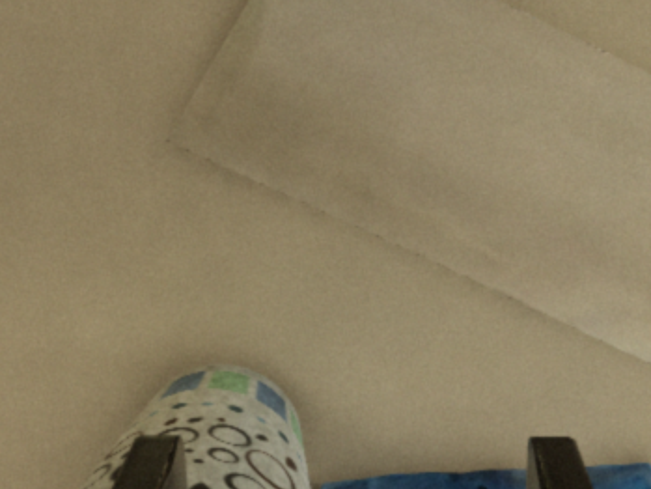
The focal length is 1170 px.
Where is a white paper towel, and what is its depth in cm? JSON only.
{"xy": [413, 114], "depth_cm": 36.0}
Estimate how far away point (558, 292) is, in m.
0.380
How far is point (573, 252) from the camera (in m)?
0.375
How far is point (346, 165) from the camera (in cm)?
36.6
